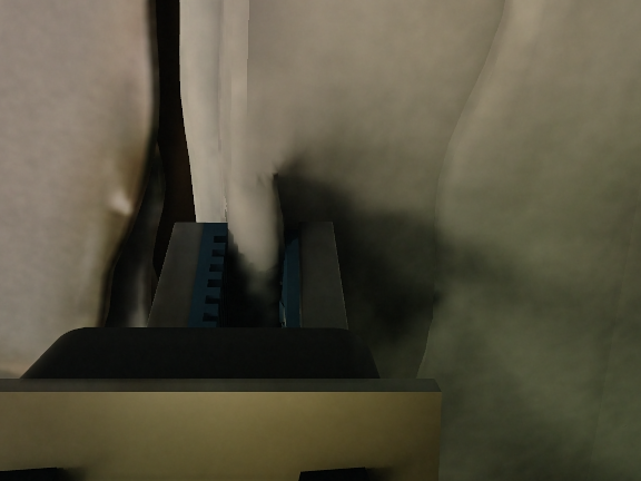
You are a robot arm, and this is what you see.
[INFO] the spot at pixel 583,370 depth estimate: 17.2 cm
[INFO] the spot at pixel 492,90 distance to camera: 14.0 cm
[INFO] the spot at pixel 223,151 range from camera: 13.5 cm
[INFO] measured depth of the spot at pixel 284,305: 12.0 cm
